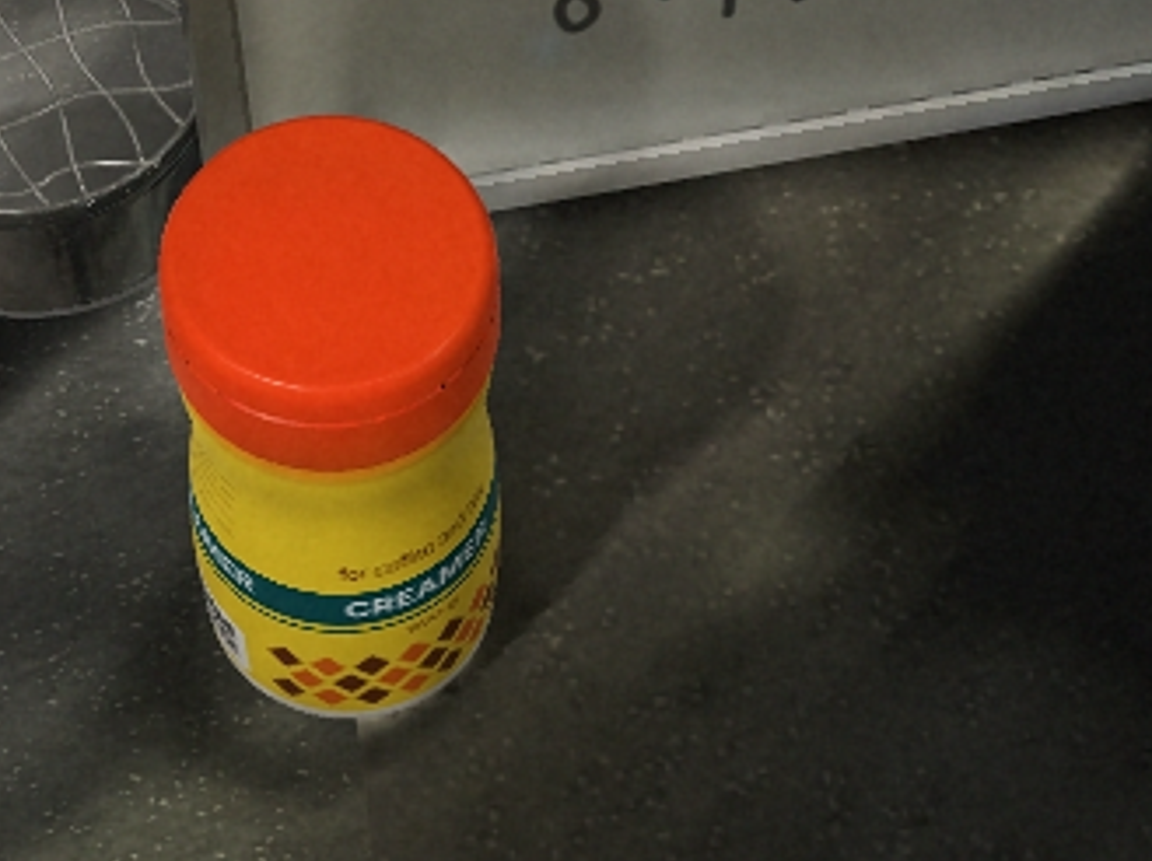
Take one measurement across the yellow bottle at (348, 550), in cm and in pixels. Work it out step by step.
Physical size ≈ 7.0 cm
Endpoints: (196, 559), (500, 542)
Apparent size = √((500 - 196)² + (559 - 542)²) = 304 px
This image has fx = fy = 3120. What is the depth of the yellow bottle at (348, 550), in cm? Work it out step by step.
Distance from the camera = focal length × physical size / apparent size = 3120 × 7.0 / 304 = 71.8 cm
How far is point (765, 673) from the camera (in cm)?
76.5
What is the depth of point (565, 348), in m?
0.815
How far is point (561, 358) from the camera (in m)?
0.813
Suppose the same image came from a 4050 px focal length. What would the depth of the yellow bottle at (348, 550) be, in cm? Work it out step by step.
Distance from the camera = focal length × physical size / apparent size = 4050 × 7.0 / 304 = 93.3 cm
